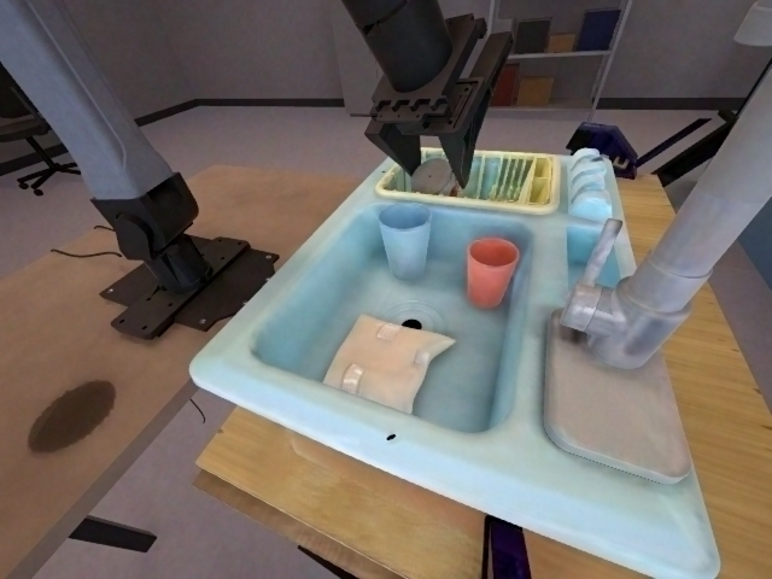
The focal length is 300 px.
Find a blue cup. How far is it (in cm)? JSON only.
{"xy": [403, 238], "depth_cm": 26.9}
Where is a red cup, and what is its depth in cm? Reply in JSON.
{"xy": [484, 267], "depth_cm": 24.1}
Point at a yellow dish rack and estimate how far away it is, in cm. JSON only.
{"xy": [543, 162], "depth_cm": 35.4}
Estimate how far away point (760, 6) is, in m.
0.118
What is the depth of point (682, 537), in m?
0.114
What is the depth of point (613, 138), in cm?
46.3
